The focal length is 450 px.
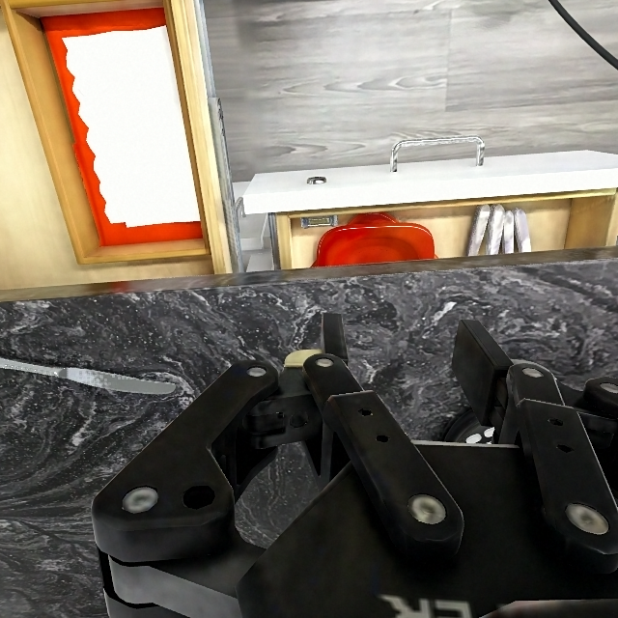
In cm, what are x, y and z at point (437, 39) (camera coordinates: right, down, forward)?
(31.8, -66.5, 110.4)

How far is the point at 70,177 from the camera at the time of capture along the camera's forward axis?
497 mm

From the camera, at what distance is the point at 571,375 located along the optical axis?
49.0cm

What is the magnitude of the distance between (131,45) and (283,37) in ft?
2.455

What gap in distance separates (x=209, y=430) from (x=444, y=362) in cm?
41.9

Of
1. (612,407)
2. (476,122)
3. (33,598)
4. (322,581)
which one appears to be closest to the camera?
(322,581)

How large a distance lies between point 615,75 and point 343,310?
1190 mm

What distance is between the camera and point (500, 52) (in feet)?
3.674

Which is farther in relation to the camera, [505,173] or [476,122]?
[476,122]

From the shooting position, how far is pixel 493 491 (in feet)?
0.278

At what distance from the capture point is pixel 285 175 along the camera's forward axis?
56.2cm

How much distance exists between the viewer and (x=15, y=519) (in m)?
0.554

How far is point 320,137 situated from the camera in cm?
118.9

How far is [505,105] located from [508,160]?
0.761 metres

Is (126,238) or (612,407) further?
(126,238)

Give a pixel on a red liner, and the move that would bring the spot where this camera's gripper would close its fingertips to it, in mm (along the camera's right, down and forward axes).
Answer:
[171,230], offset (-203, -108, 379)

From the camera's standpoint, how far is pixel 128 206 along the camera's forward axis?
1.754ft

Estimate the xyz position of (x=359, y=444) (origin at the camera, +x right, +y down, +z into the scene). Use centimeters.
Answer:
(1.0, 2.6, 8.6)

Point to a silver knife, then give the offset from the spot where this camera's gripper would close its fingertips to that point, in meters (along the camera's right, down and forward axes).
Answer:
(115, 384), offset (-0.237, 0.069, 0.299)
